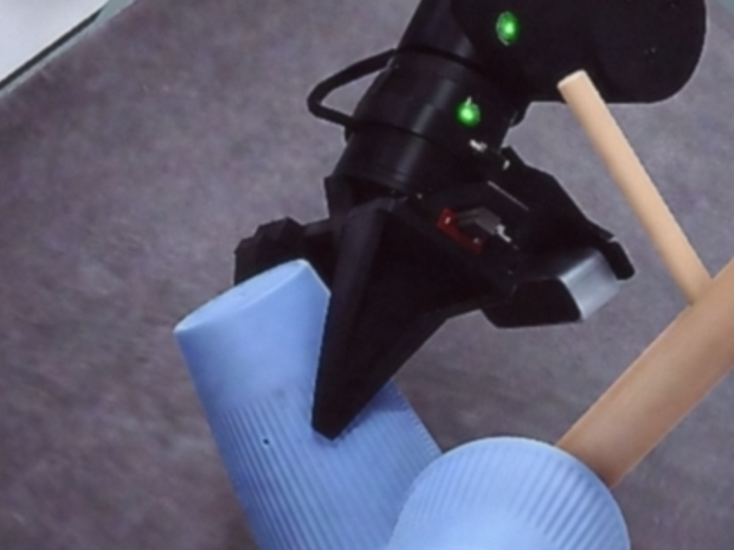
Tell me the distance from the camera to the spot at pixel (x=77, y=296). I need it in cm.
103.1
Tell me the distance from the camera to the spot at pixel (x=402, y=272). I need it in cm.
82.5
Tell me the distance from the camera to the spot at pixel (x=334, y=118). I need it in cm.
87.0
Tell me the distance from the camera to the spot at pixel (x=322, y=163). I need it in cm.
118.1
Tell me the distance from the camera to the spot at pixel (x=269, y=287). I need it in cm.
82.3
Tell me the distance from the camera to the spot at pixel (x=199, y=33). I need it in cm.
119.8
